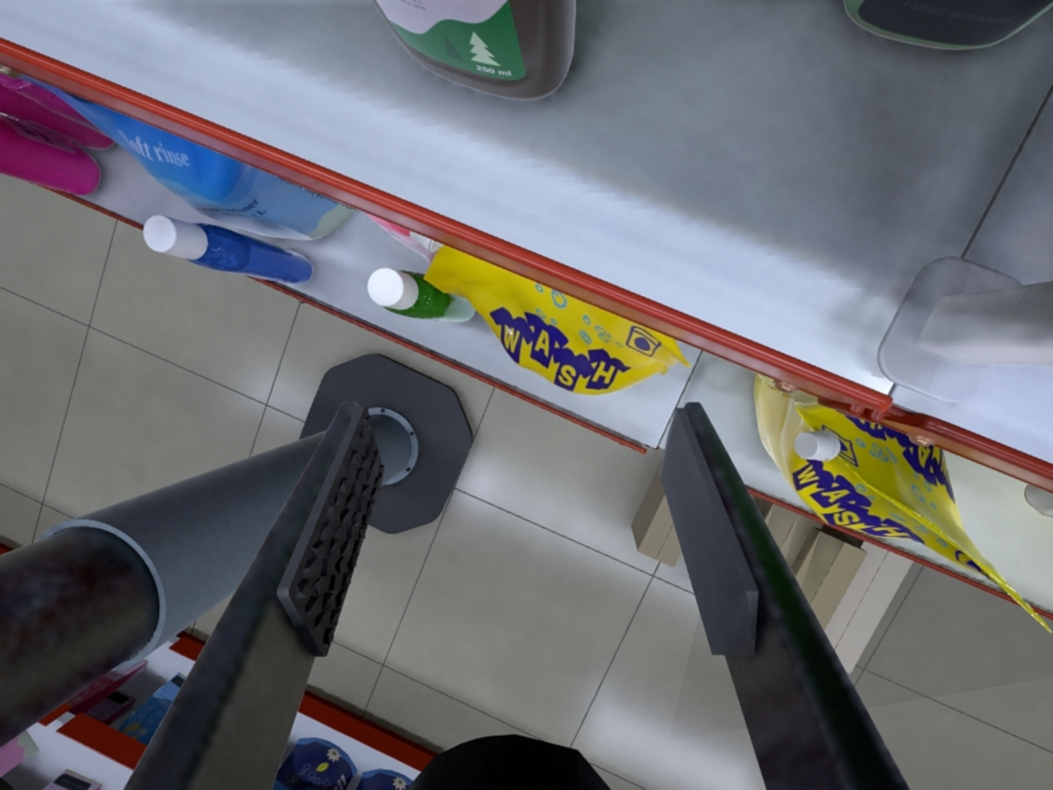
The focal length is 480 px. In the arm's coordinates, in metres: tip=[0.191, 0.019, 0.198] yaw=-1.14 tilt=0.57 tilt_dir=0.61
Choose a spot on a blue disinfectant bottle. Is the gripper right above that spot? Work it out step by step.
Blue disinfectant bottle: at (260, 256)
Going straight down, the gripper lands at: (561, 375)
Gap right in the picture ~ -0.292 m
Gap up in the picture ~ 0.110 m
Picture right, in the arm's axes = (cos(yaw), sin(yaw)) = (cos(-1.14), sin(-1.14)) = (0.418, -0.909)
Picture up, in the arm's axes = (-sin(yaw), cos(yaw)) = (0.909, 0.418)
Move = gap right * picture right + gap up * picture up = -0.292 * (0.418, -0.909) + 0.110 * (0.909, 0.418) = (-0.022, 0.311) m
New position = tip + move = (0.191, 0.019) + (-0.022, 0.311) = (0.169, 0.330) m
Distance to move = sqrt((-0.022)**2 + 0.311**2) = 0.312 m
Lined up (within 0.02 m)? 0.312 >= 0.02, so no
